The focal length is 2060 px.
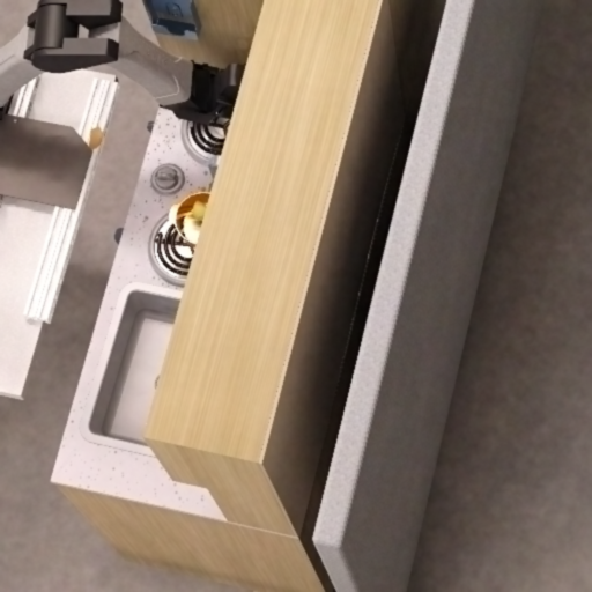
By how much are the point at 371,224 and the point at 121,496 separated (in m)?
0.559

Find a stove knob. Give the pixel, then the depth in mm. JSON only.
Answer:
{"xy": [169, 177], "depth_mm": 3220}

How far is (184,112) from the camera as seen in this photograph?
10.055ft

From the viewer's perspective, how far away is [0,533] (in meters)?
3.713

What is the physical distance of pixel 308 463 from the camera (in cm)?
298.3

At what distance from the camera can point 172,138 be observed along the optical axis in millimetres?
3263

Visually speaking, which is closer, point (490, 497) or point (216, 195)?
point (216, 195)

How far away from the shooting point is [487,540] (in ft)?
11.865

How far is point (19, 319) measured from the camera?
10.296ft

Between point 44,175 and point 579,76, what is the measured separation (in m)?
1.178

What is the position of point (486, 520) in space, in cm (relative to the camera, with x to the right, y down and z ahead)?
(33.5, 39.7, 362.8)

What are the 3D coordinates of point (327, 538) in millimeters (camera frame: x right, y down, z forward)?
(40, 307, 2603)

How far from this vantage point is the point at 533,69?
3.894 meters

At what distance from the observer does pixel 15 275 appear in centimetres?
316.2

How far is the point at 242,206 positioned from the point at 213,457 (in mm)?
338

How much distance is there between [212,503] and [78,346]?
0.825m

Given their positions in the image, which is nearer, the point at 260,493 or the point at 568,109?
the point at 260,493

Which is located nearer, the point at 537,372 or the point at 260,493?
the point at 260,493
